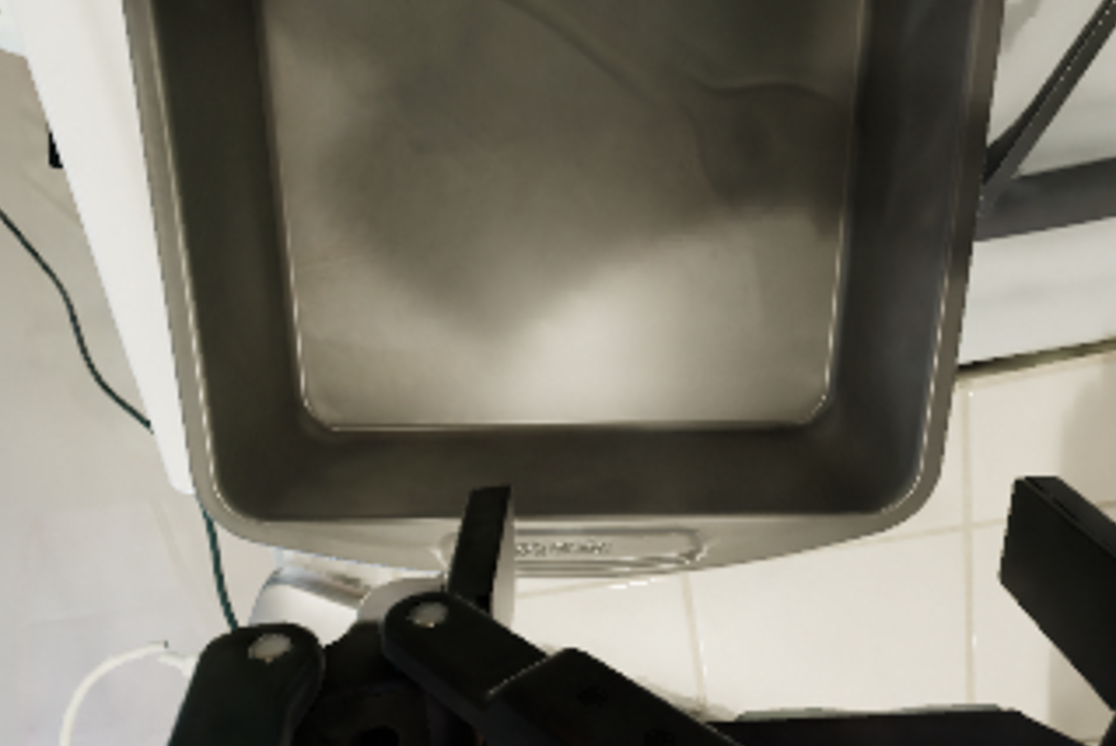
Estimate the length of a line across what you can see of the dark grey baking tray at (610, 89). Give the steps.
Actual size ≈ 21.8 cm
Edge pixels: (133, 78), (996, 78)
Size in the image = 996 − 133 = 863 px
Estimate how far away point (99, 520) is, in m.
1.354
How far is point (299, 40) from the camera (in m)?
0.266
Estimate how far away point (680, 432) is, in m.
0.306
